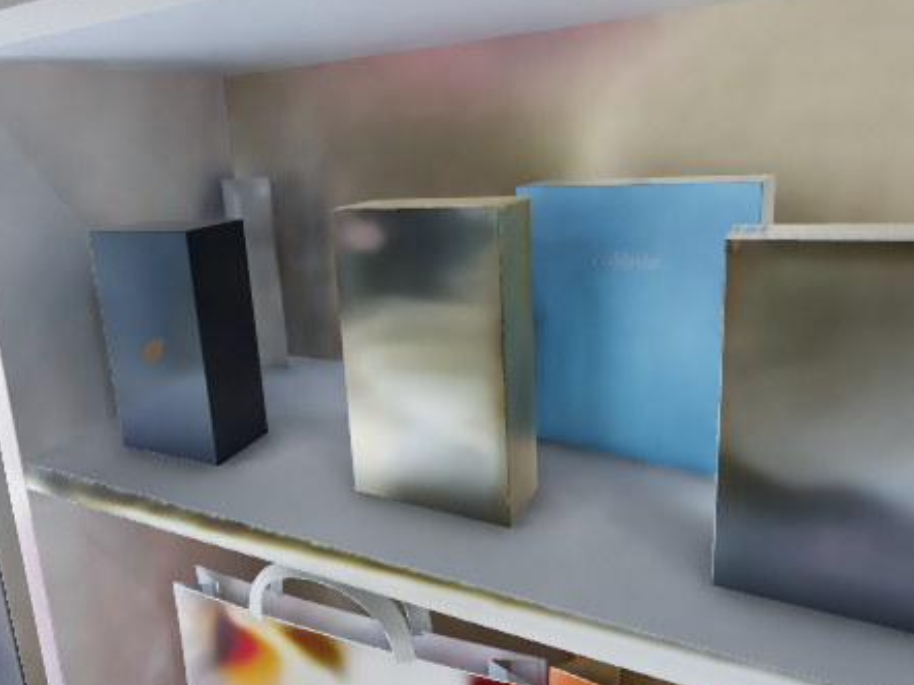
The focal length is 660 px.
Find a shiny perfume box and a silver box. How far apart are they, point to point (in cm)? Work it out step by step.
Shiny perfume box: pixel (463, 390), depth: about 27.3 cm
Silver box: pixel (830, 423), depth: about 20.4 cm
Gap in the image plane: about 10.5 cm
Depth gap = 27.3 - 20.4 = 6.9 cm
Total distance = sqrt(gap in the image plane^2 + depth gap^2) = sqrt(10.5^2 + 6.9^2) = 12.6 cm
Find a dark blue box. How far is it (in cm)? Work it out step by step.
Pixel: (176, 368)
Edges: (165, 221), (193, 462)
Size in pixels = sqrt((193 - 165)^2 + (462 - 221)^2) = 243 px
Physical size: about 13.0 cm
Depth = focal length * physical size / size in pixels = 660 * 13.0 / 243 = 35.3 cm
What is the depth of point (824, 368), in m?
0.202
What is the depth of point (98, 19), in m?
0.272
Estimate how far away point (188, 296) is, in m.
0.332
